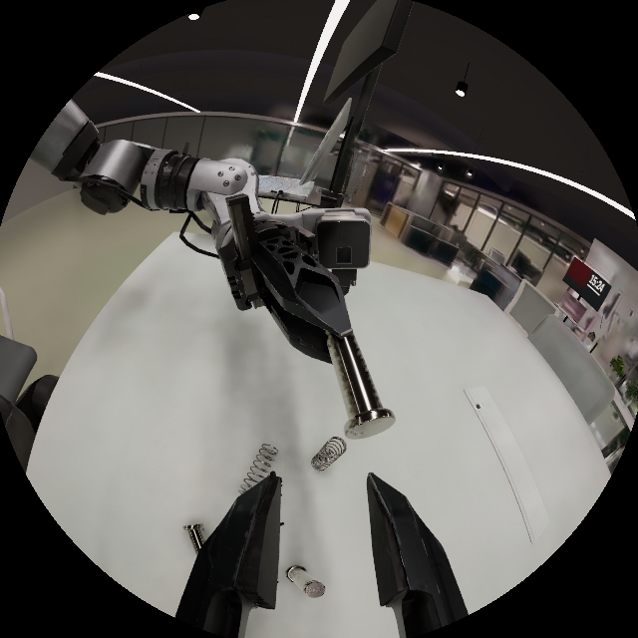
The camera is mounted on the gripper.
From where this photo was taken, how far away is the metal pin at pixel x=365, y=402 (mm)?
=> 66 mm
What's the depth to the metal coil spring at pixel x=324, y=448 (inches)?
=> 6.1 in
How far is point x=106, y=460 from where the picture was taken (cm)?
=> 10.9 cm
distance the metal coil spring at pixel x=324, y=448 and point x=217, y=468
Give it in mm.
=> 94 mm
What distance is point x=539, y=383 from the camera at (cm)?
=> 39.5 cm
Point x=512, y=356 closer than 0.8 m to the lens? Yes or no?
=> yes
